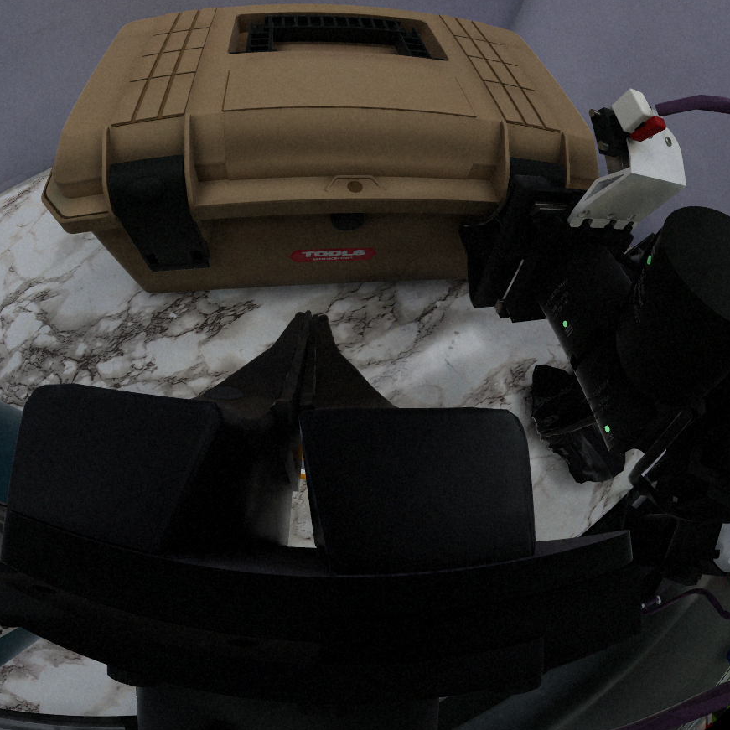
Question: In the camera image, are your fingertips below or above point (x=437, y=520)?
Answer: Above.

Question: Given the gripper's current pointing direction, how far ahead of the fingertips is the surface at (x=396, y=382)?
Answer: Around 69 millimetres.

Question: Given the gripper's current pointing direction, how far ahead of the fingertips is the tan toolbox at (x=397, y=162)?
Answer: Around 128 millimetres.

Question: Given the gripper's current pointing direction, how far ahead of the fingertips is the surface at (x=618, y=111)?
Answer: Around 68 millimetres.

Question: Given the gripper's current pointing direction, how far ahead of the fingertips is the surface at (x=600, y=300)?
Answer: Around 20 millimetres.

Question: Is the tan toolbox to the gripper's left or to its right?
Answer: Right.

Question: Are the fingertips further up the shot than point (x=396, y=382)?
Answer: Yes.

